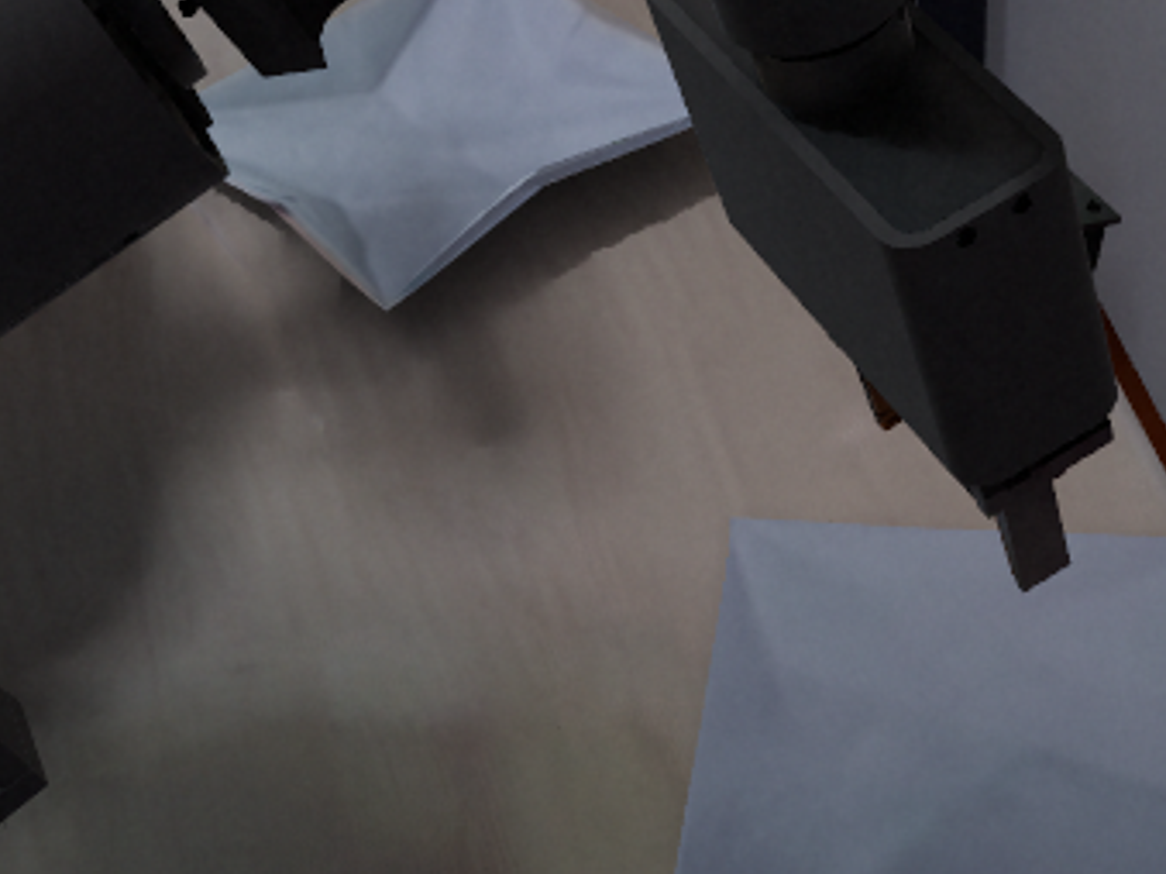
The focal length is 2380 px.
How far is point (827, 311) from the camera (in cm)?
60.2
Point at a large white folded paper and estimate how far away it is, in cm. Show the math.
Location: (510, 108)
Edges: (280, 206), (601, 7)
Span in pixels = sqrt((601 - 280)^2 + (206 - 7)^2) = 378 px
Physical span ≈ 18.3 cm
Depth = focal length * physical span / span in pixels = 2380 * 18.3 / 378 = 115.2 cm
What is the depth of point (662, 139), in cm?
113.0
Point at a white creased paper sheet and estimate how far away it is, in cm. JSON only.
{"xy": [1105, 700], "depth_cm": 87.4}
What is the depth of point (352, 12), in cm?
115.9
